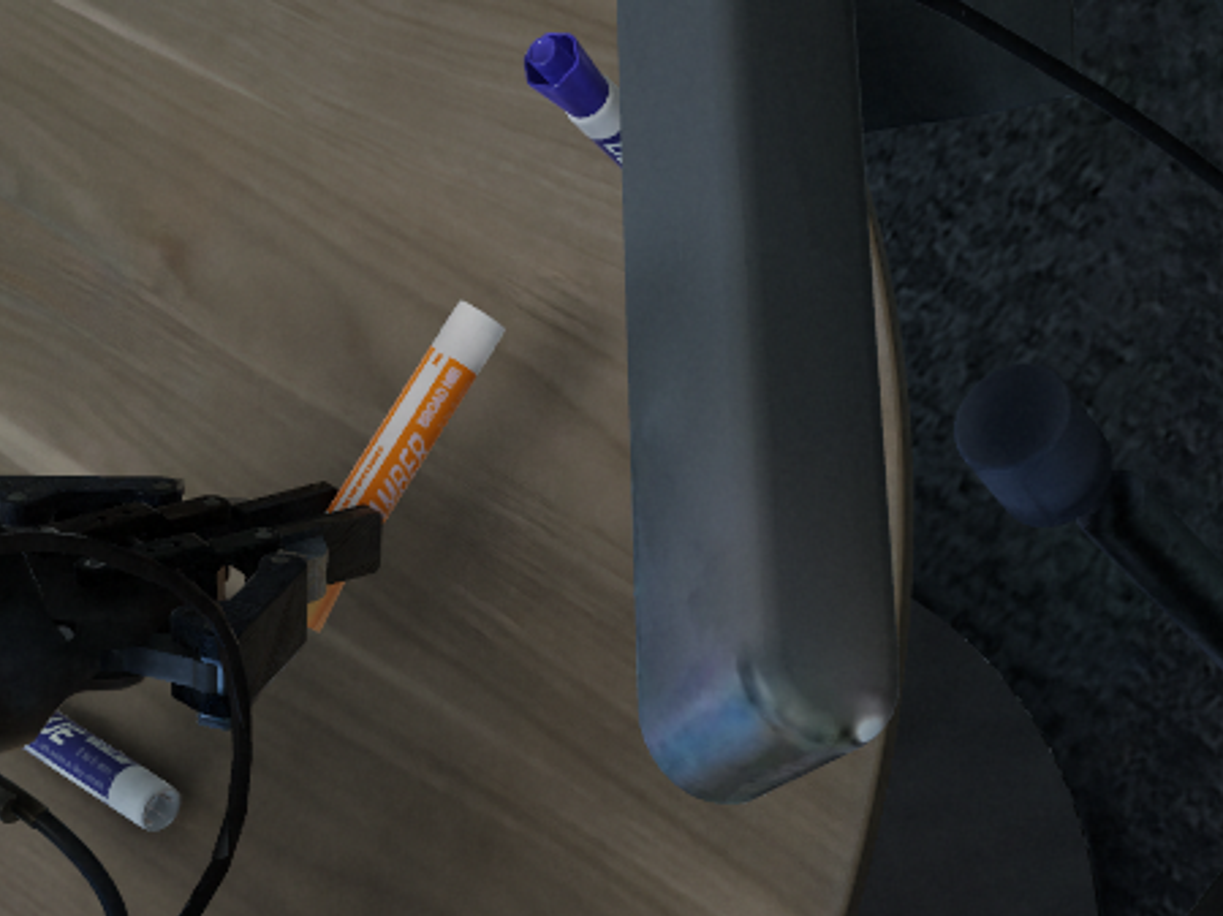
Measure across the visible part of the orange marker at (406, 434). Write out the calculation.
Physical size ~ 7.2 cm
Endpoints: (364, 502), (484, 312)
Size in pixels = sqrt((484 - 364)**2 + (502 - 312)**2) = 225 px
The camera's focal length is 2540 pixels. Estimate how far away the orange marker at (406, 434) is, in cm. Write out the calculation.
Distance = focal length * physical size / size in pixels = 2540 * 7.2 / 225 = 81.3 cm
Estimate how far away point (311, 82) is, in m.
0.958
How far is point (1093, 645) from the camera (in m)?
1.549
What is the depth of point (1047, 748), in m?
1.535
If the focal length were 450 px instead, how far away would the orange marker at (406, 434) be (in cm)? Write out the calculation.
Distance = focal length * physical size / size in pixels = 450 * 7.2 / 225 = 14.4 cm
